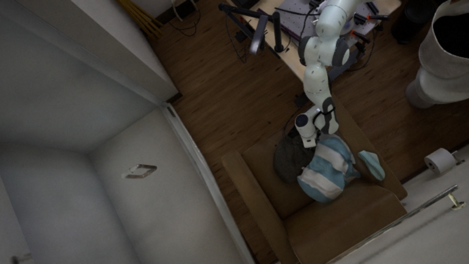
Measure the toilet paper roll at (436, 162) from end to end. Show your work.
Real span: about 14.7 cm
Edges: (428, 167), (451, 154)
Span in the image = sqrt((451 - 428)^2 + (167 - 154)^2) = 26 px
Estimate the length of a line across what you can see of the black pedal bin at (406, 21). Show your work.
Real span: about 20.3 cm
Edges: (401, 11), (422, 28)
Span in the image = sqrt((422 - 401)^2 + (28 - 11)^2) = 27 px
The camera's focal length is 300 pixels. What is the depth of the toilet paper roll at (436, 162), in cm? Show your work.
Distance from the camera = focal length * real span / span in the image = 300 * 14.7 / 26 = 169.6 cm
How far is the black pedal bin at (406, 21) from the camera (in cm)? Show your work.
Distance from the camera = focal length * real span / span in the image = 300 * 20.3 / 27 = 225.6 cm
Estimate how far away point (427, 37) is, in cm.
175.0
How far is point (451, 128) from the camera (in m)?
2.23
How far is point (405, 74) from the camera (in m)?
2.35
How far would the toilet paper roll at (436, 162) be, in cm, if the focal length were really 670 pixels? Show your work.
Distance from the camera = focal length * real span / span in the image = 670 * 14.7 / 26 = 378.8 cm
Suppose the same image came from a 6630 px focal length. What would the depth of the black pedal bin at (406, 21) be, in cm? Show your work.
Distance from the camera = focal length * real span / span in the image = 6630 * 20.3 / 27 = 4984.8 cm
